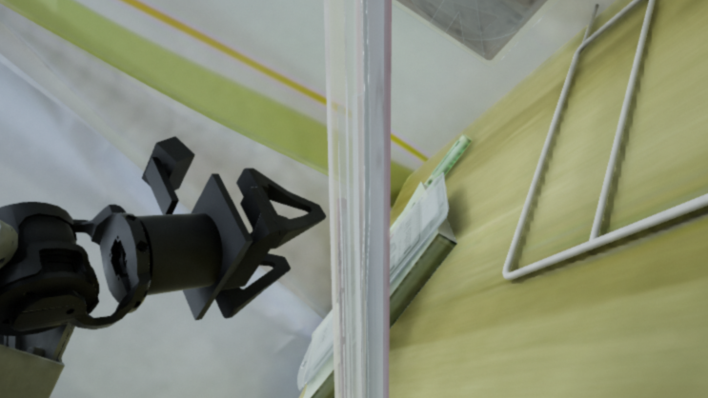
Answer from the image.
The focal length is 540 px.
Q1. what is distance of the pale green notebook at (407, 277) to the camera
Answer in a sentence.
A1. From the viewpoint of this photo, the pale green notebook at (407, 277) is 42.1 centimetres away.

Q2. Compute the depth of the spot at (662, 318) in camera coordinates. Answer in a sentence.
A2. The z-distance from the camera to the spot at (662, 318) is 19.3 centimetres.

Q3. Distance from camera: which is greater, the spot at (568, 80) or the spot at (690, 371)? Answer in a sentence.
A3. Between the spot at (568, 80) and the spot at (690, 371), the object deeper in the scene is the spot at (568, 80).

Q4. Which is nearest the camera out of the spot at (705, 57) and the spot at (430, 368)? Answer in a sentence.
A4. Between the spot at (705, 57) and the spot at (430, 368), the one closer to the camera is the spot at (705, 57).

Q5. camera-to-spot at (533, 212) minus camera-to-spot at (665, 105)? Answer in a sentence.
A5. The depth gap between the spot at (665, 105) and the farther spot at (533, 212) is 5.9 centimetres.

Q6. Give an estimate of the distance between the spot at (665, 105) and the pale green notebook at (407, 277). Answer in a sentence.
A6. Measured point to point, the spot at (665, 105) and the pale green notebook at (407, 277) are 21.5 centimetres apart.

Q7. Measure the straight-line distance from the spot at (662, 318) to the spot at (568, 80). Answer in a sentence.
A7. The straight-line distance between the spot at (662, 318) and the spot at (568, 80) is 23.8 centimetres.

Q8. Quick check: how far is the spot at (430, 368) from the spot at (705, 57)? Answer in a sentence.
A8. The actual distance between the spot at (430, 368) and the spot at (705, 57) is close to 22.0 centimetres.

